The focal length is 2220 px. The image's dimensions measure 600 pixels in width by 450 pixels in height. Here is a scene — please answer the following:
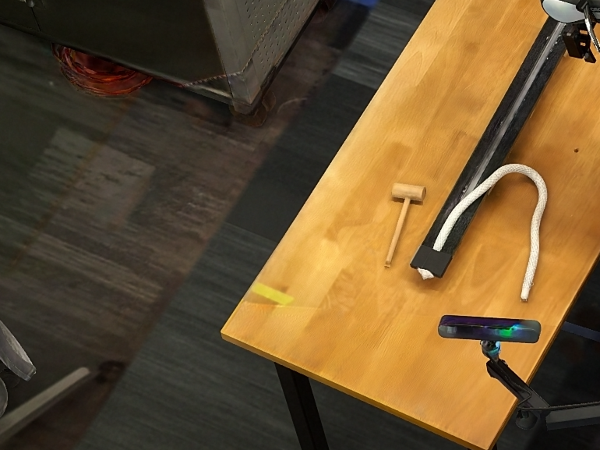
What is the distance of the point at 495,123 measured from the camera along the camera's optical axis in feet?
14.857

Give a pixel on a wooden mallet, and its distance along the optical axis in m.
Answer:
(406, 193), 4.503 m

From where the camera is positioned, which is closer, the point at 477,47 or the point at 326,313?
the point at 326,313

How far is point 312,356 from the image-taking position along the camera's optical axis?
14.323ft

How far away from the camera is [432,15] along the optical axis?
477.2 cm

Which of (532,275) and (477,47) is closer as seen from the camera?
(532,275)

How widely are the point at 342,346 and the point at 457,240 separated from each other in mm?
311

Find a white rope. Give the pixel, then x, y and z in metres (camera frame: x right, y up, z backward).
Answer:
(536, 177), at (0.478, 0.096, -4.484)

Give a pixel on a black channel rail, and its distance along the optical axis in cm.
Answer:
(520, 89), 456.4 cm

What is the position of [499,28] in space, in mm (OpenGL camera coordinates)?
(426, 418, -4727)

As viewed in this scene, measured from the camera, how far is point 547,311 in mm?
4344

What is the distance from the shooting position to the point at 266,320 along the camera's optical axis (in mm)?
4424

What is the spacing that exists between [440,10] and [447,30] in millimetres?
58

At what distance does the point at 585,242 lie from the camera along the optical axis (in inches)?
173.83

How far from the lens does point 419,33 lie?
15.587ft

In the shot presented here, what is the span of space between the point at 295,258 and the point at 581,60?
0.745m

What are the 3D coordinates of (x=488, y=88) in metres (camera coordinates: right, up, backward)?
(0.396, 0.286, -4.648)

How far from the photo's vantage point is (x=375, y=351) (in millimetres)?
4351

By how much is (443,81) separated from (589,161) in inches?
14.55
